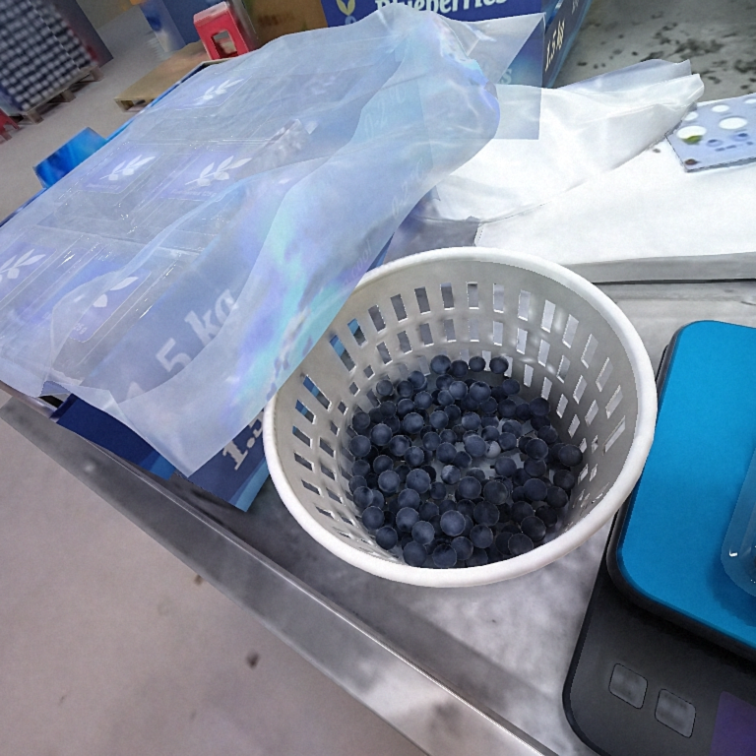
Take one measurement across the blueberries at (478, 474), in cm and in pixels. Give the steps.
Physical span ~ 14.0 cm
Opposite edges: (354, 463), (574, 483)
Apparent span = sqrt((574 - 354)**2 + (483 - 463)**2) = 221 px
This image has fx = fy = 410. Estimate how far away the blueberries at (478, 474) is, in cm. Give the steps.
Distance = focal length * physical span / apparent span = 410 * 14.0 / 221 = 26.0 cm
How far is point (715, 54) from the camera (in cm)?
48.9
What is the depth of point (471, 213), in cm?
40.3
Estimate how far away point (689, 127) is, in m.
0.40
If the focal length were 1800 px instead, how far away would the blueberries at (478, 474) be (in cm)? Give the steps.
Distance = focal length * physical span / apparent span = 1800 * 14.0 / 221 = 114.0 cm
